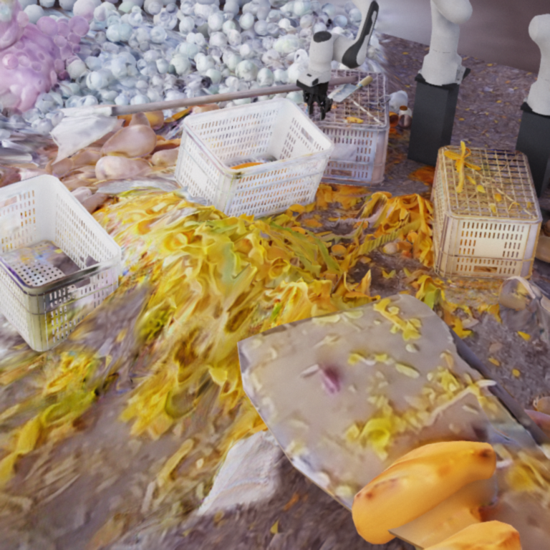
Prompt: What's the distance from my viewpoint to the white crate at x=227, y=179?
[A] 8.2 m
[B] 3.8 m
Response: B

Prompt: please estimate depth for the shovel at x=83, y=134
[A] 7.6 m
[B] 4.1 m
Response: B

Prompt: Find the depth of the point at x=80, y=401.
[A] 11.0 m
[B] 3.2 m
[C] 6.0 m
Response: B

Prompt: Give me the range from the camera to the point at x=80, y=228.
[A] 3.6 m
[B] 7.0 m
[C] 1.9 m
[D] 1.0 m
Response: A

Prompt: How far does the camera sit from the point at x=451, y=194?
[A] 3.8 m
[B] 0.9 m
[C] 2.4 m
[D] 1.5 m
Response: A

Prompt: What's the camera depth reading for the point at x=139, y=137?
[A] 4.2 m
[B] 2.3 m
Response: A

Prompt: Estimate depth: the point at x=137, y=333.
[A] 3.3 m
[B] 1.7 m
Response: A

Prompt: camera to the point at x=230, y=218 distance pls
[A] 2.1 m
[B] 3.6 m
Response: B

